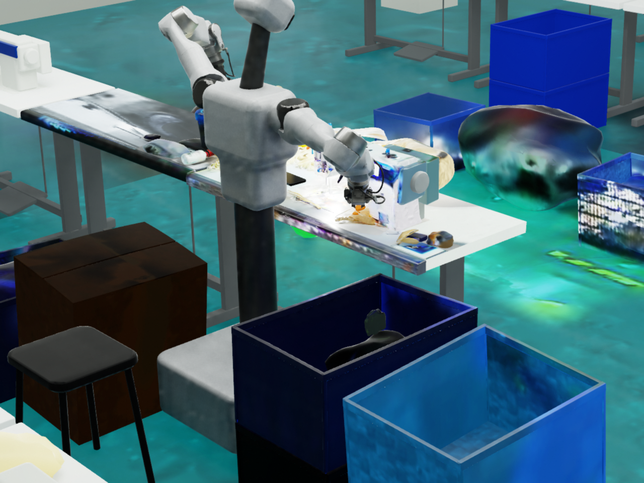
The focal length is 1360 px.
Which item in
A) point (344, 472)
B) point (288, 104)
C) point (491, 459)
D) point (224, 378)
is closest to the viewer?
point (491, 459)

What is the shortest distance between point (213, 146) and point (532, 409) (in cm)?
130.2

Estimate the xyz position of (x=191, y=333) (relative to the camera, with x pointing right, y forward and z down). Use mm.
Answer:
(-461, 4811, 327)

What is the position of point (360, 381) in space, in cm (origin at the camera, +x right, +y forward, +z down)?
(10.9, 378.2, 39.1)

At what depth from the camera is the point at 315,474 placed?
382.8 centimetres

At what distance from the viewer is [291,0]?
4177mm

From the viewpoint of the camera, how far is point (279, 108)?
412.3 cm

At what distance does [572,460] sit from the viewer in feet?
12.112

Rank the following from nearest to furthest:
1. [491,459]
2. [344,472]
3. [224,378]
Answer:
[491,459] < [344,472] < [224,378]

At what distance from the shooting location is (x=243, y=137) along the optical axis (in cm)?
420.0

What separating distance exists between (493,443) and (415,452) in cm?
20.0

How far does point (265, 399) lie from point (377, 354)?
370 millimetres

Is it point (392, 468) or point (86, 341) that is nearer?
point (392, 468)

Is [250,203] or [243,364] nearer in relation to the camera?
[243,364]

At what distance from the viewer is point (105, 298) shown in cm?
449.3

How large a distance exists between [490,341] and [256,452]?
769mm

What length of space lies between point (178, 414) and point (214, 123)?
100.4cm

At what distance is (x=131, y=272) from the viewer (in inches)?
182.86

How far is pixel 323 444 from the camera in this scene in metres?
3.751

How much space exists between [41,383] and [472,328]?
4.261 feet

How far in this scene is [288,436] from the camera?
3.883 metres

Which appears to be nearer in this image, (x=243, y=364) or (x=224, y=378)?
(x=243, y=364)

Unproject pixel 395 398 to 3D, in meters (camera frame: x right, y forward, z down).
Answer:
(0.205, 3.802, 0.439)
